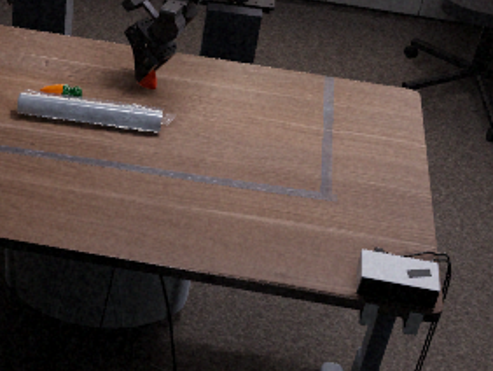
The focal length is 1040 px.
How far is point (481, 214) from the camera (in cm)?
353.0
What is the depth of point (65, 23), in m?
2.716
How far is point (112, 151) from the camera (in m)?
2.126
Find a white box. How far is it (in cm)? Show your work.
Location: (397, 286)
Endpoints: (400, 302), (405, 255)
Span in the image = √((405 - 400)² + (302 - 255)²) = 47 px
Physical span ≈ 8.8 cm
Depth = focal length × physical span / span in the image = 1040 × 8.8 / 47 = 194.7 cm
